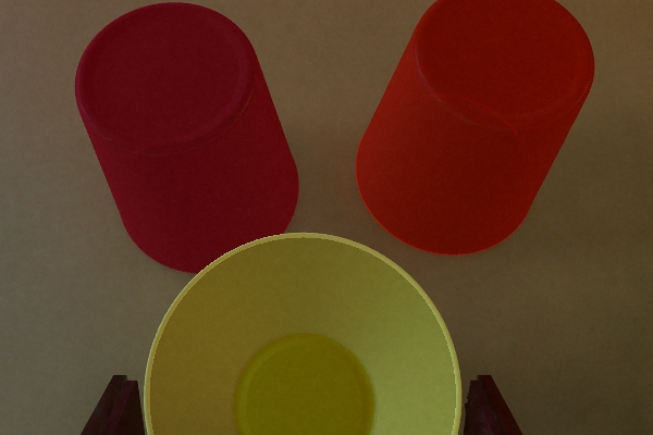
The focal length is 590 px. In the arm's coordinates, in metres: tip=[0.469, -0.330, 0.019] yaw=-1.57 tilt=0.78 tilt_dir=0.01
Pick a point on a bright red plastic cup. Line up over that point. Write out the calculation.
Bright red plastic cup: pixel (443, 109)
Where the gripper would land: (303, 420)
Offset right in the image ≈ 0.040 m
Offset up in the image ≈ 0.082 m
Image right, in the arm's axes = (cos(yaw), sin(yaw)) = (cos(-1.57), sin(-1.57)) = (0.001, -1.000)
Image up, in the arm's axes = (-sin(yaw), cos(yaw)) = (1.000, 0.001)
Move = offset right × image right + offset up × image up = 0.040 × (0.001, -1.000) + 0.082 × (1.000, 0.001) = (0.082, -0.040) m
Goal = tip + move = (0.469, -0.330) + (0.082, -0.040) = (0.551, -0.370) m
Length of the move = √(0.082² + (-0.040)²) = 0.091 m
Lined up before moving (within 0.02 m)? 0.091 ≥ 0.02, so no
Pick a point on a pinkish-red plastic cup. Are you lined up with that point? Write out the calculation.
Pinkish-red plastic cup: pixel (196, 175)
Where the gripper would land: (303, 420)
Offset right in the image ≈ -0.032 m
Offset up in the image ≈ 0.066 m
Image right, in the arm's axes = (cos(yaw), sin(yaw)) = (cos(-1.57), sin(-1.57)) = (0.001, -1.000)
Image up, in the arm's axes = (-sin(yaw), cos(yaw)) = (1.000, 0.001)
Move = offset right × image right + offset up × image up = -0.032 × (0.001, -1.000) + 0.066 × (1.000, 0.001) = (0.066, 0.032) m
Goal = tip + move = (0.469, -0.330) + (0.066, 0.032) = (0.535, -0.298) m
Length of the move = √(0.066² + 0.032²) = 0.073 m
Lined up (within 0.02 m)? 0.073 ≥ 0.02, so no
